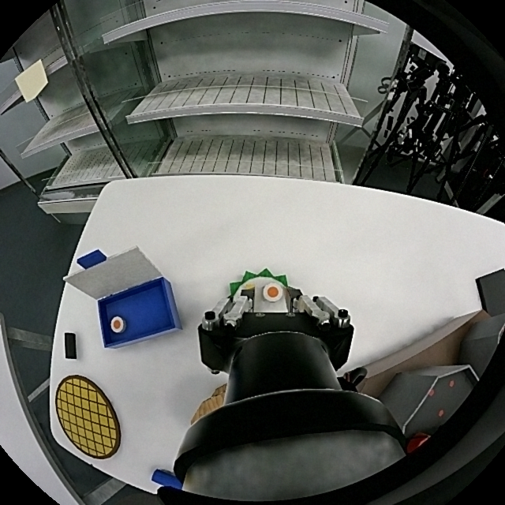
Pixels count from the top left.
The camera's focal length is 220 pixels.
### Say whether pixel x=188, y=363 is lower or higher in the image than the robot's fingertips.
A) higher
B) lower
B) lower

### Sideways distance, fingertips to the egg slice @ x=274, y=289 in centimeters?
Right 0.9cm.

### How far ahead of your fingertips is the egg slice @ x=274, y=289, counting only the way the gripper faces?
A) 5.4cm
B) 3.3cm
B) 3.3cm

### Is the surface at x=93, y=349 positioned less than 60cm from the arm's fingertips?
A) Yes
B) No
A) Yes

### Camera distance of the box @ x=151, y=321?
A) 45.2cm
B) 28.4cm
B) 28.4cm

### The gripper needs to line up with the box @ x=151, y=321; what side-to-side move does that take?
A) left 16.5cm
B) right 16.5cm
A) left 16.5cm

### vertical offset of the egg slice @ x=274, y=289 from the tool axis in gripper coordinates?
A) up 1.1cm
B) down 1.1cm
B) down 1.1cm

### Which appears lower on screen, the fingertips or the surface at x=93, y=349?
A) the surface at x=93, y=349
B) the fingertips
A) the surface at x=93, y=349

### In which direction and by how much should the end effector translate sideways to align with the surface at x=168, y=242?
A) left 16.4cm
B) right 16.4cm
A) left 16.4cm

